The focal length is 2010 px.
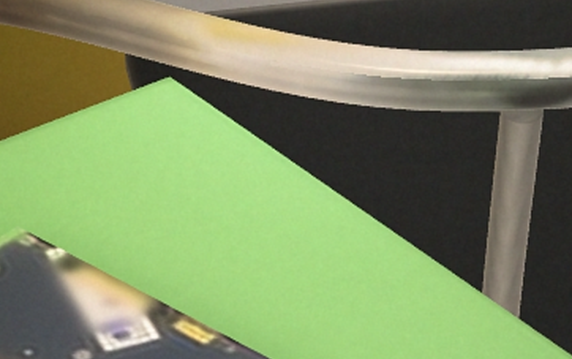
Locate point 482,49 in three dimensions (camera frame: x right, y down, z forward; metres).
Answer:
(0.114, -0.075, 1.165)

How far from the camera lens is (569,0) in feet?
3.978

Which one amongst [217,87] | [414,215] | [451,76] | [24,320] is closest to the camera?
[24,320]

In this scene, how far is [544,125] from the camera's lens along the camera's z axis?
1099 millimetres

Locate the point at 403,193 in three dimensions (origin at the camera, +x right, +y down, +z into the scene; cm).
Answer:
(6.1, 0.7, 104.6)

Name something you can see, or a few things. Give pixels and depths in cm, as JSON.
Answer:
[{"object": "long curved tube", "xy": [376, 78], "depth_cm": 60.3}]

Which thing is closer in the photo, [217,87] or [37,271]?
[37,271]

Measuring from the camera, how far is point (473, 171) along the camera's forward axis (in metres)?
1.063

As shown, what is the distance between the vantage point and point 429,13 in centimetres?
120.0

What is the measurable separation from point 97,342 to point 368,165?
2.325 feet

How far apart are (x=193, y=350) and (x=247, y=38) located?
0.260 metres

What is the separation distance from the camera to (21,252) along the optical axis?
0.387 metres

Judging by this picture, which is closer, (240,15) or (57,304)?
(57,304)

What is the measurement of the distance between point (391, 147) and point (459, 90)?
0.481 metres

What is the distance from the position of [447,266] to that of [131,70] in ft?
0.874

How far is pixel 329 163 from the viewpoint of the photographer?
1.069 meters

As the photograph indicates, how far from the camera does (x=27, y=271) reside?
382 mm

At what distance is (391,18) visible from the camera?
1.195m
